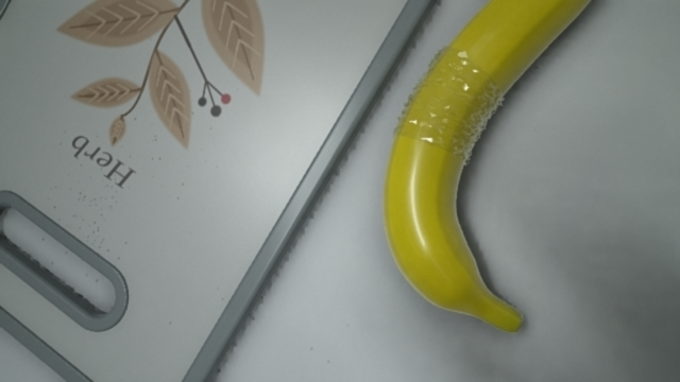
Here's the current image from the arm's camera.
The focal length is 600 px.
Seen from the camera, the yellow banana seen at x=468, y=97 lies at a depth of 10.0 inches.
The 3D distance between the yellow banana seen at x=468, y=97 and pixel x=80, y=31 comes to 8.8 inches.
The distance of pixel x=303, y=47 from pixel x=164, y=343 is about 6.7 inches.
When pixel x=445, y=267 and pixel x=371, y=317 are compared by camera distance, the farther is pixel x=371, y=317.
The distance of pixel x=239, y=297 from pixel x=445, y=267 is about 4.3 inches.
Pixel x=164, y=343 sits 12.4 inches from the camera.
